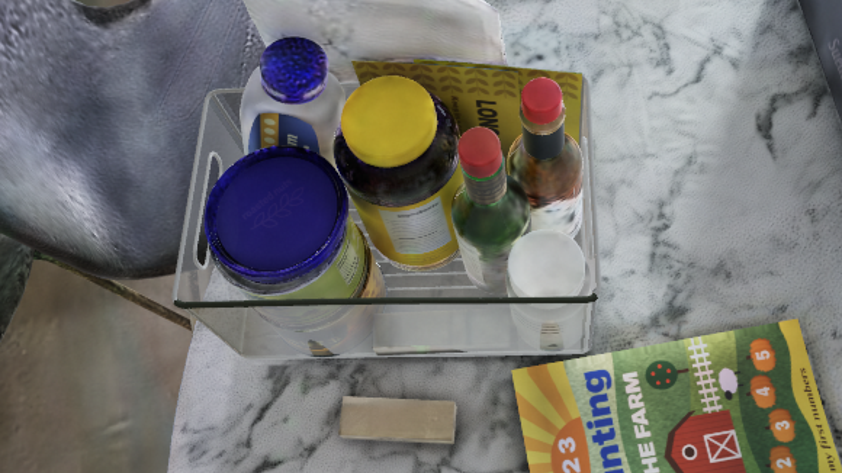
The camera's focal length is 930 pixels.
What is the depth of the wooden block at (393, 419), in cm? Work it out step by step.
True size ≈ 7.6 cm
Edges: (341, 417), (455, 422)
Size in pixels = √((455 - 341)² + (422 - 417)²) = 114 px
Distance = focal length · true size / size in pixels = 930 · 7.6 / 114 = 62.0 cm
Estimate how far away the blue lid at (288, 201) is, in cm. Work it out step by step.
True size ≈ 8.6 cm
Edges: (225, 265), (329, 161)
Size in pixels = √((329 - 225)² + (265 - 161)²) = 147 px
Distance = focal length · true size / size in pixels = 930 · 8.6 / 147 = 54.4 cm
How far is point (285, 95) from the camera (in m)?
0.538
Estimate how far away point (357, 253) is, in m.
0.585
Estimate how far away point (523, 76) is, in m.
0.572
